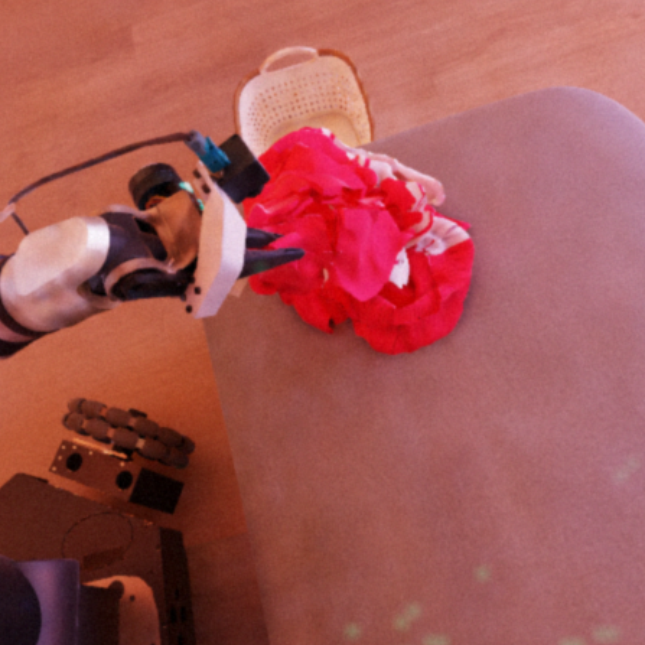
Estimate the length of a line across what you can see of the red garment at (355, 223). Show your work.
Physical size ≈ 18.2 cm
Edges: (244, 206), (426, 235)
Size in the image = √((426 - 244)² + (235 - 206)²) = 184 px
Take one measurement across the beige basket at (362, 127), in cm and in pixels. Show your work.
Physical size ≈ 24.6 cm
Edges: (232, 105), (367, 93)
Size in the image = √((367 - 232)² + (105 - 93)²) = 136 px
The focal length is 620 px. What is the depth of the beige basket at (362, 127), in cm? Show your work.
Depth = focal length · physical size / size in the image = 620 · 24.6 / 136 = 112.1 cm
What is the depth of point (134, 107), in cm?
142.1
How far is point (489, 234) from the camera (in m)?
0.657
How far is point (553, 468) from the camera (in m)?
0.533
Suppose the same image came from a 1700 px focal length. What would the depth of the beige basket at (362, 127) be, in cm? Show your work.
Depth = focal length · physical size / size in the image = 1700 · 24.6 / 136 = 307.5 cm
